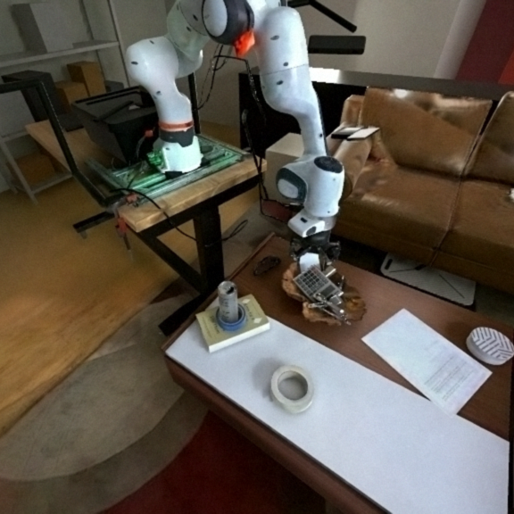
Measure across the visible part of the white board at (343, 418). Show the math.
Actual size ~ 29.4 cm
Opposite edges: (319, 464), (369, 369)
Size in the image = sqrt((369 - 319)**2 + (464 - 369)**2) = 107 px
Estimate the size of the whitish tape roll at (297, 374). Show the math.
Actual size ~ 11.7 cm
Opposite edges: (270, 389), (314, 389)
Size in the image = 314 - 270 = 44 px
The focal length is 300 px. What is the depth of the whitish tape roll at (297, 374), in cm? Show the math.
Depth = focal length * actual size / size in the image = 300 * 11.7 / 44 = 79.8 cm
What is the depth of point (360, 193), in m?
1.565
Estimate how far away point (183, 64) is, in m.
0.881
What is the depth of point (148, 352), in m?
1.389
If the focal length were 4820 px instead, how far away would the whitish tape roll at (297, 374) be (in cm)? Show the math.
Depth = focal length * actual size / size in the image = 4820 * 11.7 / 44 = 1281.7 cm
